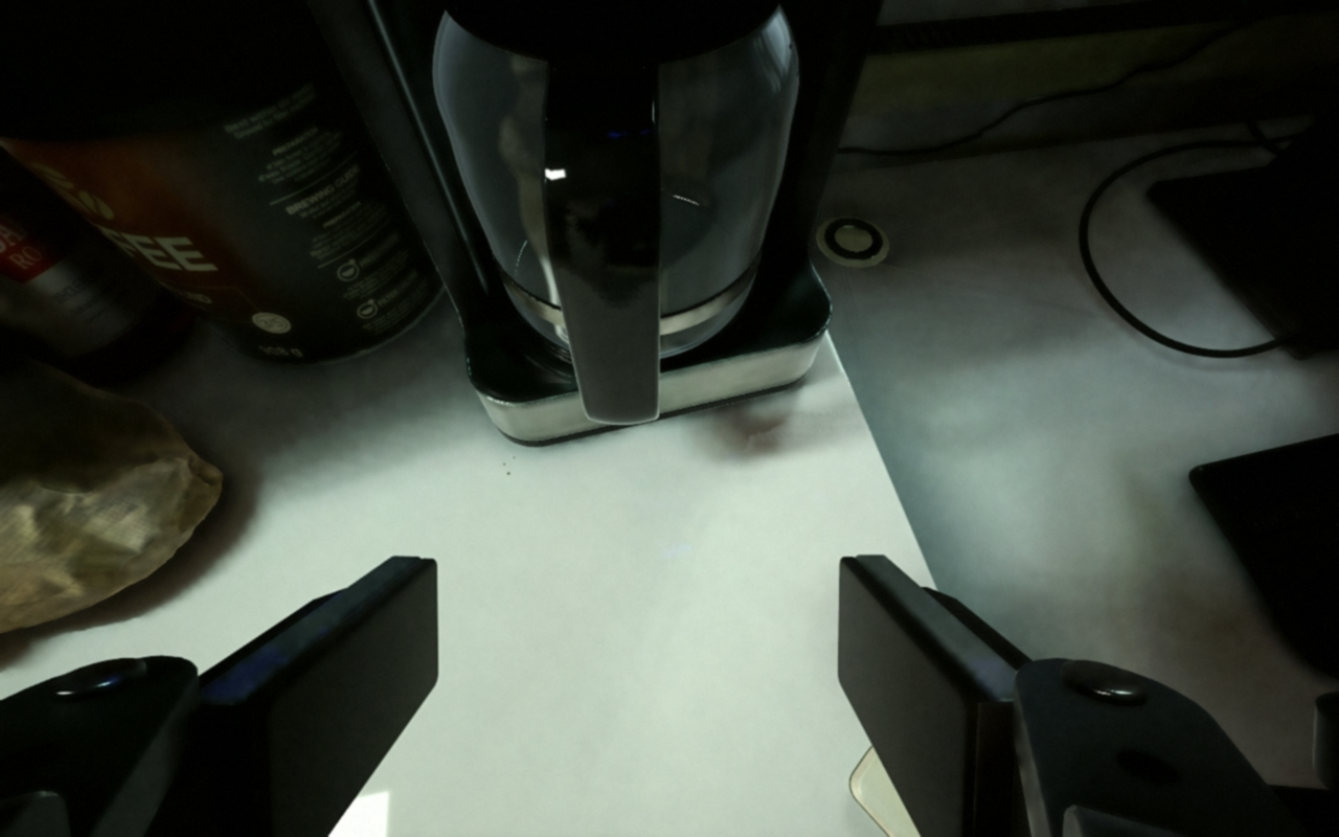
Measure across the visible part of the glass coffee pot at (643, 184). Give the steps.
Physical size ≈ 12.4 cm
Edge pixels: (474, 212), (770, 212)
Apparent size = 770 − 474 = 296 px
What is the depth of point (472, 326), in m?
0.291
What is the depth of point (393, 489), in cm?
30.0
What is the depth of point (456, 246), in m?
0.252
